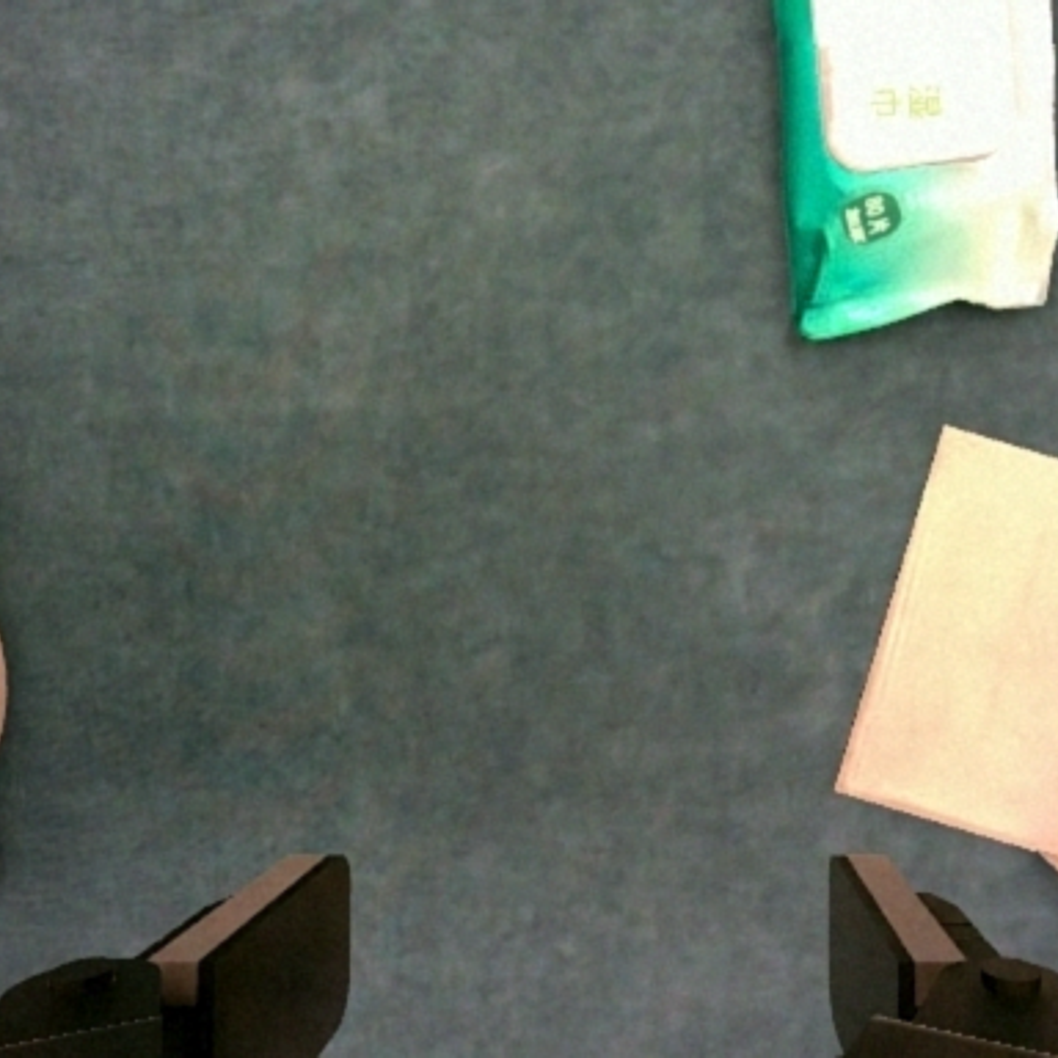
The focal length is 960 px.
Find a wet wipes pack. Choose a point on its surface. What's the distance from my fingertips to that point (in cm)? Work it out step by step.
Where the fingertips would meet: pixel (588, 933), depth ≈ 12.5 cm
Wet wipes pack: pixel (946, 196), depth ≈ 36.9 cm
Ahead = object depth - fingertip depth = 36.9 - 12.5 = 24.4 cm
Right of the fingertips ≈ 11.7 cm
Down from the fingertips ≈ -18.0 cm
Straight-line distance = √(ahead² + right² + down²) = √(24.4² + 11.7² + (-18.0)²) = 32.5 cm
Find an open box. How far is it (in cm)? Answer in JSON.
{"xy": [998, 709], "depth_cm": 39.5}
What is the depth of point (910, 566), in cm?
39.6
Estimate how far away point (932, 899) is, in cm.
11.8
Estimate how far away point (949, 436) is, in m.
0.397
